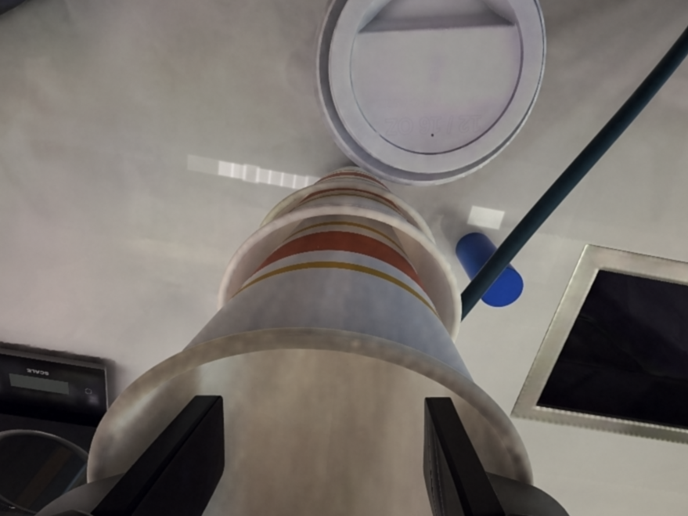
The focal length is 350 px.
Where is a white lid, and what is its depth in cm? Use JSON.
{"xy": [443, 93], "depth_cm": 12.9}
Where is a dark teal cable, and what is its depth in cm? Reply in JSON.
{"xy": [491, 272], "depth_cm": 17.1}
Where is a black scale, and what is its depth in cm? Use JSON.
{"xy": [23, 387], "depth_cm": 31.8}
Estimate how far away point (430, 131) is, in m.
0.133
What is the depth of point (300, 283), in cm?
8.2
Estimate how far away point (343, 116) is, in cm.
13.0
